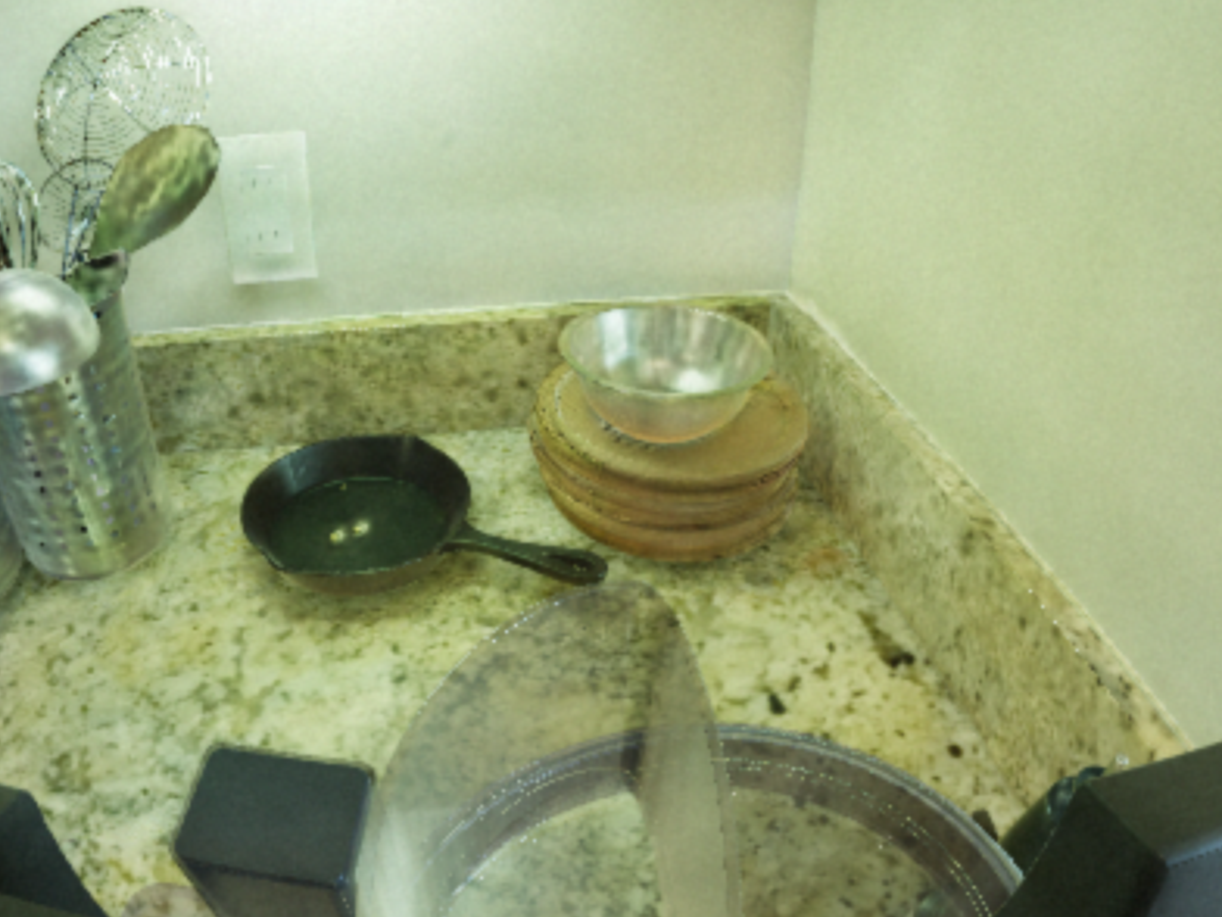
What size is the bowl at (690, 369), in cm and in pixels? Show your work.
Real size: about 12.2 cm
Edge pixels: (574, 371), (769, 371)
Size in the image = 769 - 574 = 195 px
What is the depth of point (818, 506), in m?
0.59
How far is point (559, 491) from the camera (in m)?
0.56
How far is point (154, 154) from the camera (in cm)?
43.7
